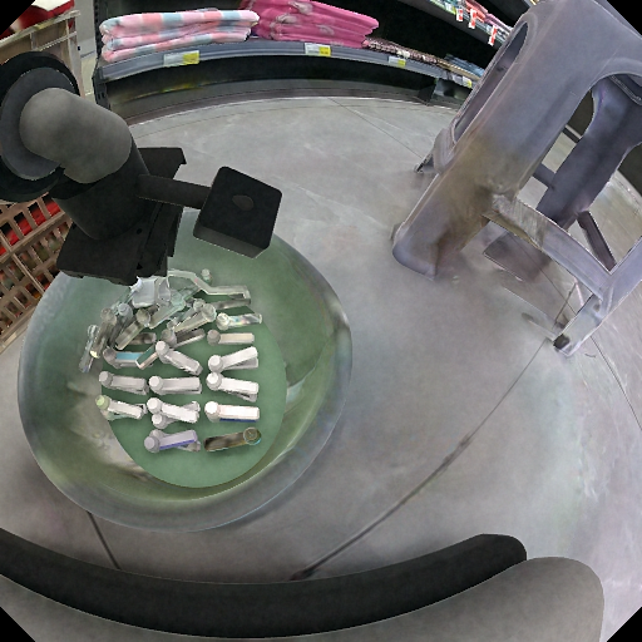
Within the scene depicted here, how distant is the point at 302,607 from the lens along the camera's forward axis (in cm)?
11.5

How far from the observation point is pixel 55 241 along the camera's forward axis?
9.35 inches

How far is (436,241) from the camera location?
356 millimetres

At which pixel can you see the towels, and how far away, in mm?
(212,25), 401 mm

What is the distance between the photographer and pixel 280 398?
274 millimetres

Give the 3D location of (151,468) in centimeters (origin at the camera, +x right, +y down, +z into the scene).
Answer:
(-15.4, 13.3, 21.4)

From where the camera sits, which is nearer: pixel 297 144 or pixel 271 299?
pixel 271 299

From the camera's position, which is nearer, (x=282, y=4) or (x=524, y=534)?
(x=524, y=534)

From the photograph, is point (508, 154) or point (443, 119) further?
point (443, 119)

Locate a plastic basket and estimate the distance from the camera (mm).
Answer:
(9, 334), 228 mm

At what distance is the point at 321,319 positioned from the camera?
0.809 ft

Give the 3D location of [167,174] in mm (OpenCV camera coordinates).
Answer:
(-100, -95, 159)

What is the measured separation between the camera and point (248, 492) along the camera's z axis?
13.8 centimetres

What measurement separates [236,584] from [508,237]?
0.69 meters

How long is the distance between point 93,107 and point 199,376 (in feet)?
0.80

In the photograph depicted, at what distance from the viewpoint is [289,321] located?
293 millimetres

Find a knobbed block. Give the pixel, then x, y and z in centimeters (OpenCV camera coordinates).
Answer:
(197, 320), at (-12.1, -0.1, 27.3)

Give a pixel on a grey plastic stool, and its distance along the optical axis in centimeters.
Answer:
(512, 113), 21.0 centimeters

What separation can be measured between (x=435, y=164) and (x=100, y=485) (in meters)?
0.49

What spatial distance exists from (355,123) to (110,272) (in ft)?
2.47

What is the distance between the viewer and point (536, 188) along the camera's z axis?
0.76 m
